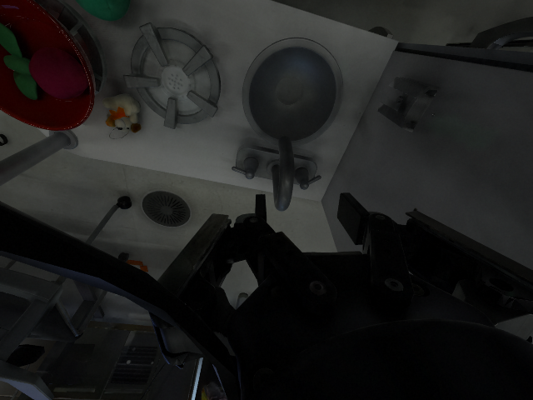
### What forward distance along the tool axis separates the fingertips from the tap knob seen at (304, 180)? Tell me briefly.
Still 0.218 m.

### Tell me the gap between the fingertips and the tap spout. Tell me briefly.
I estimate 0.102 m.

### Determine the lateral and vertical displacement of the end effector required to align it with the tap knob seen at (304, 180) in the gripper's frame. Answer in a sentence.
Move the gripper 0.048 m to the right and 0.057 m down.

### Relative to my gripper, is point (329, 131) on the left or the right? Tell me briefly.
That's right.

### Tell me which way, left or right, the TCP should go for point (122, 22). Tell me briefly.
Left, judging by the image.

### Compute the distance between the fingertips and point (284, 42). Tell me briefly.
Looks like 0.270 m.

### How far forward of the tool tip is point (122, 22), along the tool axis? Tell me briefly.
That'd be 0.227 m.

